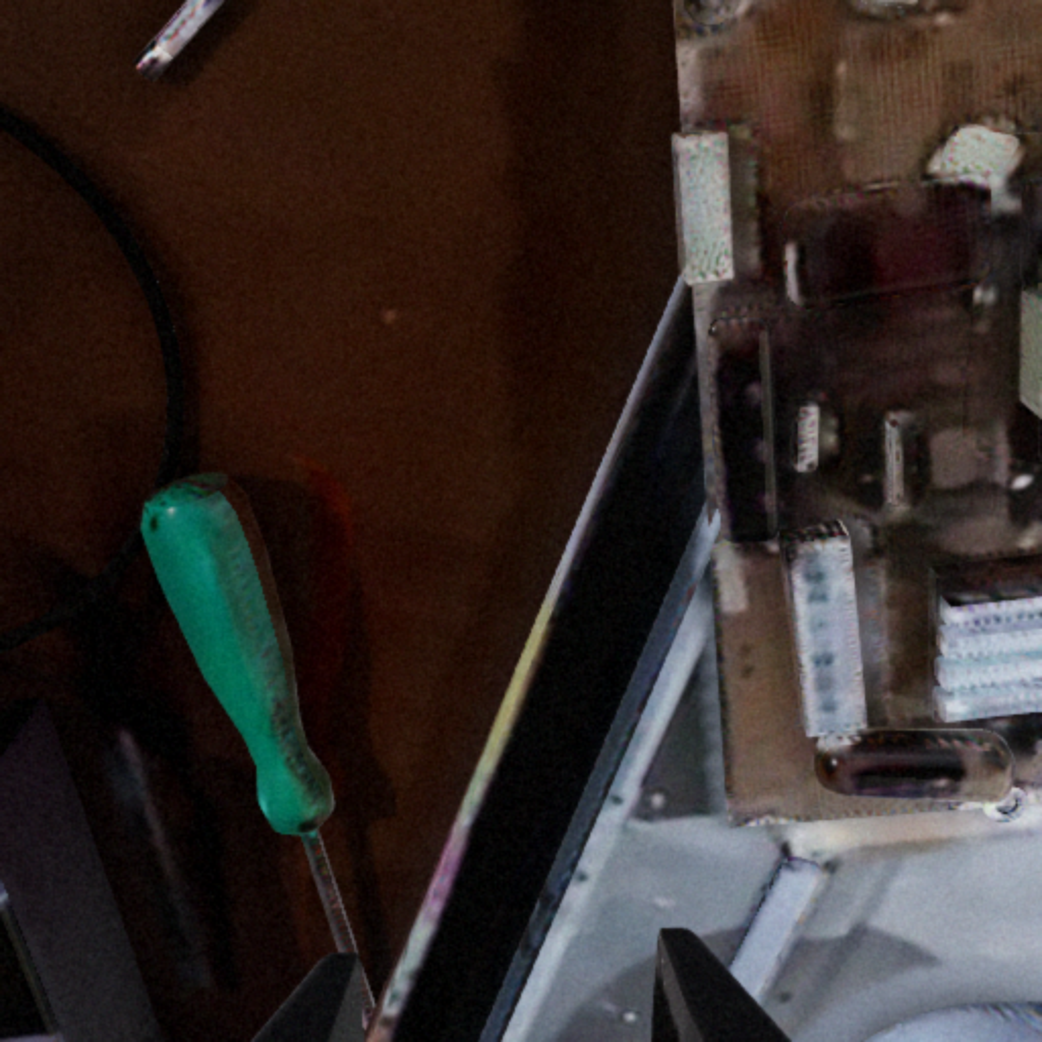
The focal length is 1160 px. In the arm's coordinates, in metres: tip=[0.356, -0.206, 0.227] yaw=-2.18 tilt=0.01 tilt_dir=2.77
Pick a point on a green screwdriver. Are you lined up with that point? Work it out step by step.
Green screwdriver: at (245, 611)
Where the gripper would land: (507, 487)
Offset right in the image ~ -0.051 m
Offset up in the image ~ -0.018 m
Image right, in the arm's axes = (cos(yaw), sin(yaw)) = (cos(-2.18), sin(-2.18)) = (-0.572, -0.820)
Image up, in the arm's axes = (-sin(yaw), cos(yaw)) = (0.820, -0.572)
Move = offset right * image right + offset up * image up = -0.051 * (-0.572, -0.820) + (-0.018) * (0.820, -0.572) = (0.014, 0.052) m
Goal = tip + move = (0.356, -0.206) + (0.014, 0.052) = (0.370, -0.154) m
Length of the move = sqrt(0.014**2 + 0.052**2) = 0.054 m
Lined up (within 0.02 m)? 0.054 >= 0.02, so no
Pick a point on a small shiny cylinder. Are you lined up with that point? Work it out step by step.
Small shiny cylinder: at (153, 58)
Where the gripper would land: (507, 487)
Offset right in the image ~ -0.061 m
Offset up in the image ~ 0.080 m
Image right, in the arm's axes = (cos(yaw), sin(yaw)) = (cos(-2.18), sin(-2.18)) = (-0.572, -0.820)
Image up, in the arm's axes = (-sin(yaw), cos(yaw)) = (0.820, -0.572)
Move = offset right * image right + offset up * image up = -0.061 * (-0.572, -0.820) + 0.080 * (0.820, -0.572) = (0.100, 0.004) m
Goal = tip + move = (0.356, -0.206) + (0.100, 0.004) = (0.456, -0.202) m
Length of the move = sqrt(0.100**2 + 0.004**2) = 0.100 m
Lined up (within 0.02 m)? 0.100 >= 0.02, so no
